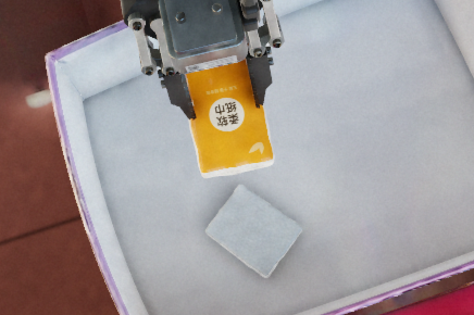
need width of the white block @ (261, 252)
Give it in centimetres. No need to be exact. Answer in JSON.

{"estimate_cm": 6}

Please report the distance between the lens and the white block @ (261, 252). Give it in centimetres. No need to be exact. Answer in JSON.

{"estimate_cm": 75}

